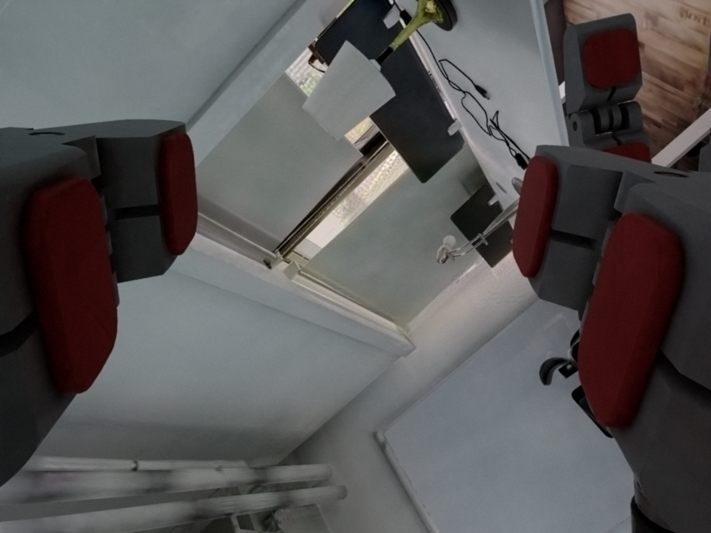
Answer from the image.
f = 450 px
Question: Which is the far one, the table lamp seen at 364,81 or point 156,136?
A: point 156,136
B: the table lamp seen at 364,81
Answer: B

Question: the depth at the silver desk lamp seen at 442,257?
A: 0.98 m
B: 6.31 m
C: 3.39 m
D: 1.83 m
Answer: D

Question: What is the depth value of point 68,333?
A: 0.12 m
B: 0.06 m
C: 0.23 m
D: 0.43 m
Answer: B

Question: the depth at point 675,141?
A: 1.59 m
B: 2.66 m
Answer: A

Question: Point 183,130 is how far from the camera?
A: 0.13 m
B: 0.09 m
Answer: A

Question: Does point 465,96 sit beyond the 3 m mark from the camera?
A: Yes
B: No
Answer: B

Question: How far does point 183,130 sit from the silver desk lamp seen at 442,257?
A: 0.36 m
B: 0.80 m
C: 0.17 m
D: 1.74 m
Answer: D

